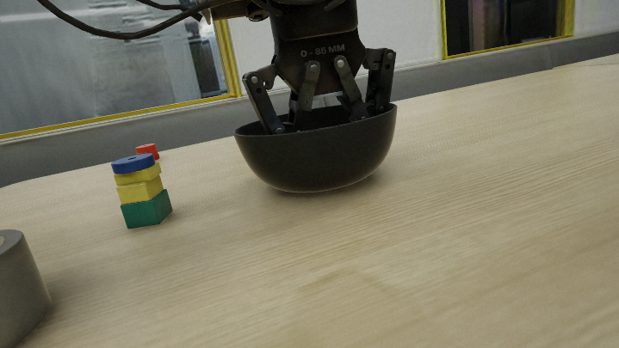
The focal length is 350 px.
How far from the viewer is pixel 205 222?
31.6 cm

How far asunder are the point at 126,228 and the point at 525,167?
1.228ft

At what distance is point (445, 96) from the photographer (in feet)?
2.916

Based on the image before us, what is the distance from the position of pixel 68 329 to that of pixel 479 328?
21.0 cm

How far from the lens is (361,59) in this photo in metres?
0.315

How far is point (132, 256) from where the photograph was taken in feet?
0.894

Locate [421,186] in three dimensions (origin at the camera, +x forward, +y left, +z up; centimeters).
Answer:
(31.6, -10.0, -1.2)

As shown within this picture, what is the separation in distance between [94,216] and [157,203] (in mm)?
115

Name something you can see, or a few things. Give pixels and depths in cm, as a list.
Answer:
- black bowl (305, 155): 30.1 cm
- green block (152, 214): 32.7 cm
- blue ring (133, 166): 31.5 cm

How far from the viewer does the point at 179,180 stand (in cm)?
49.1

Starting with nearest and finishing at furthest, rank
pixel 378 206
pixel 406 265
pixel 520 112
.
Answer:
pixel 406 265 → pixel 378 206 → pixel 520 112

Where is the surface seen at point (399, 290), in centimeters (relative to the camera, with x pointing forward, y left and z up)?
(18.0, -4.6, -6.0)

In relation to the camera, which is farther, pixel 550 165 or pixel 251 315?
pixel 550 165

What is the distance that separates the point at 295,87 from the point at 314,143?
0.053m

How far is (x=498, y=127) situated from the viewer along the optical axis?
0.483 m

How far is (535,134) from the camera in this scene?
1.376ft

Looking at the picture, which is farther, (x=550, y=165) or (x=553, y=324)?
(x=550, y=165)

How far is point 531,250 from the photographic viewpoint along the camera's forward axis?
19.6cm
